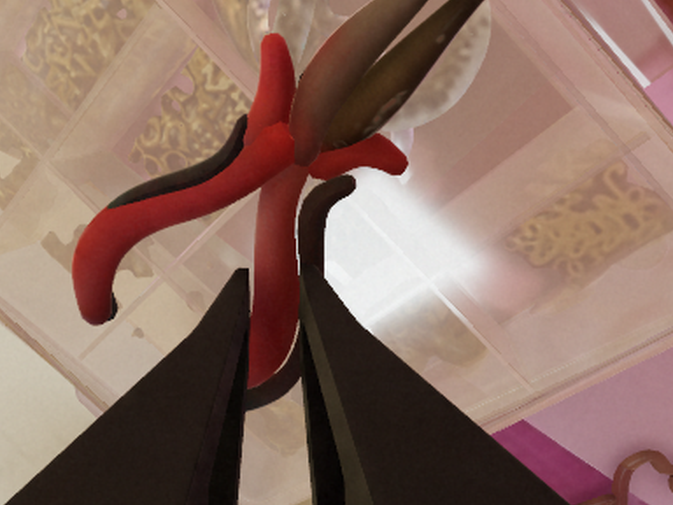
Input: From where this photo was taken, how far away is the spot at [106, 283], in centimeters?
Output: About 11.6 centimeters
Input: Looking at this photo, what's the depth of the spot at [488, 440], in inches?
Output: About 2.2 inches
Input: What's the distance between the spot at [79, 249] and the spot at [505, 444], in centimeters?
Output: About 16.7 centimeters
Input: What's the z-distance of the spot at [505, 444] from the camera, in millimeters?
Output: About 186 millimeters
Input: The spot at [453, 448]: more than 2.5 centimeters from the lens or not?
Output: Yes
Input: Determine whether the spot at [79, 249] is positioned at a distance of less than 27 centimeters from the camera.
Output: Yes
